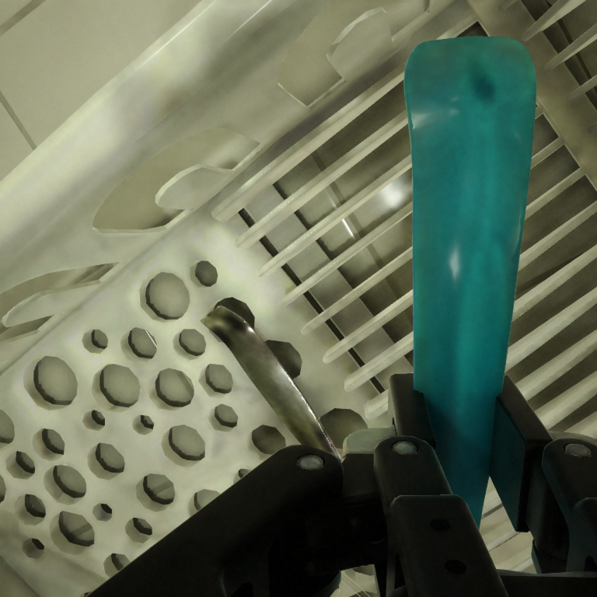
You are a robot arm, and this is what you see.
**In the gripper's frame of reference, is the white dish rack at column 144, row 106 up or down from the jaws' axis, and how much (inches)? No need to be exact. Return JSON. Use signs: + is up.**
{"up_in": 3}

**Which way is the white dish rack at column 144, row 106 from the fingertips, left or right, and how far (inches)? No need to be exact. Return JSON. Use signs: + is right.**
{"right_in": -3}

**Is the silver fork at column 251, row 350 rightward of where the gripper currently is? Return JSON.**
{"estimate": false}

